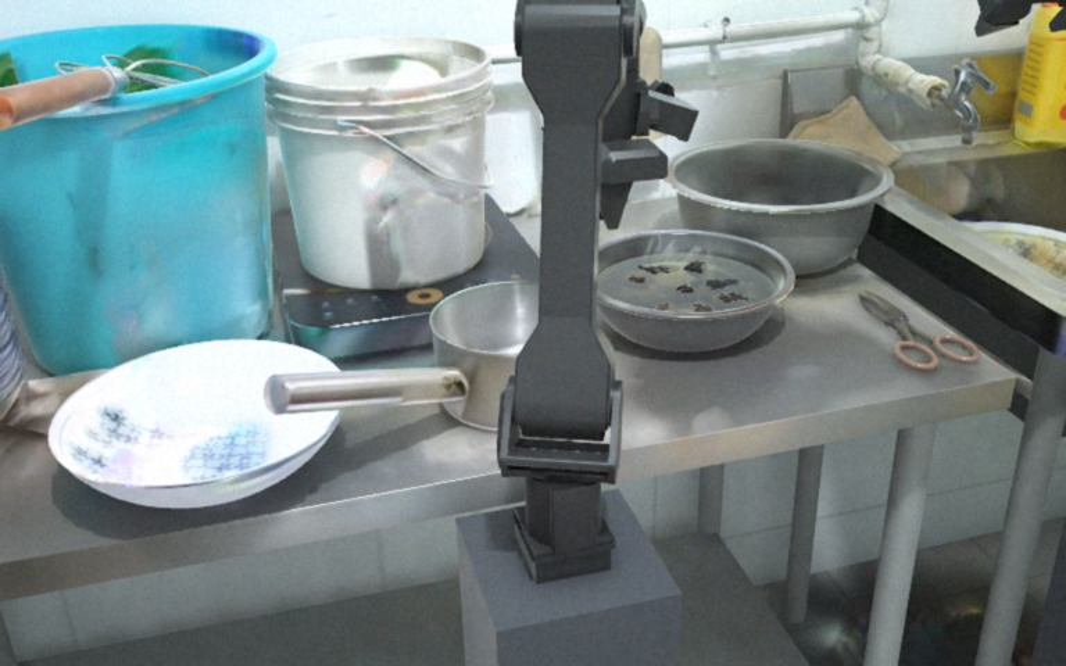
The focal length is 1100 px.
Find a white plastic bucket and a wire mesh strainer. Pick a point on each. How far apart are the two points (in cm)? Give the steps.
White plastic bucket: at (367, 190), depth ≈ 112.4 cm
Wire mesh strainer: at (22, 97), depth ≈ 71.4 cm
Difference in the image plane ≈ 16.2 cm
Depth difference = 112.4 − 71.4 = 41.0 cm
Distance = √(difference in the image plane² + depth difference²) = √(16.2² + 41.0²) = 44.1 cm
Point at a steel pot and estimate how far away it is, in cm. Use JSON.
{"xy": [482, 321], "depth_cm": 110.3}
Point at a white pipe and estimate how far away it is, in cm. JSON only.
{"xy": [893, 78], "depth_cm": 145.5}
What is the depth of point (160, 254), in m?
1.033
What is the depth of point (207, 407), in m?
1.018
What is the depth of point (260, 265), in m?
1.141
